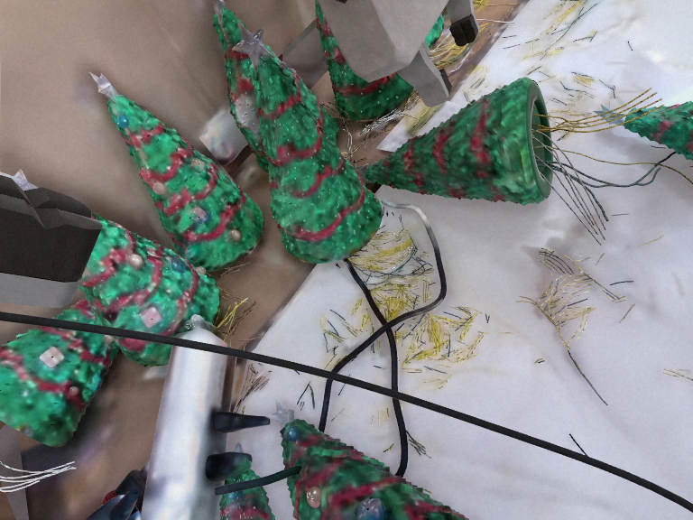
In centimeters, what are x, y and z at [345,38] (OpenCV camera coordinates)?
(-0.1, -12.7, 24.9)

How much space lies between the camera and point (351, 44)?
249 mm

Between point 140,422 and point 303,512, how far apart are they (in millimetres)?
210

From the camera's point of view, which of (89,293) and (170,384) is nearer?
(170,384)

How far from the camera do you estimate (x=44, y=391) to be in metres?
0.36

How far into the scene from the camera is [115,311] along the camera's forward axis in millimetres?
355

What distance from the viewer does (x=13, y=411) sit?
0.34 metres

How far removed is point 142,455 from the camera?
0.38m

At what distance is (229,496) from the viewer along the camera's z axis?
300 millimetres

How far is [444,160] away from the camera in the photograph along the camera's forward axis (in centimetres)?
36.9

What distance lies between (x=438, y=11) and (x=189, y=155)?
9.47 inches

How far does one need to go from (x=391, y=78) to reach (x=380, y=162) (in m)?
0.12

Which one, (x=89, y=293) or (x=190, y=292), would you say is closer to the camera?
(x=89, y=293)

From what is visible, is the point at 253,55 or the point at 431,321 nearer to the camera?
the point at 253,55

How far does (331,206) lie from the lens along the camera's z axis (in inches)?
14.68

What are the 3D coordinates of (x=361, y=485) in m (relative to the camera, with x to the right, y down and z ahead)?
(0.008, 0.127, 0.246)

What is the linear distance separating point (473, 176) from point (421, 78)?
99mm
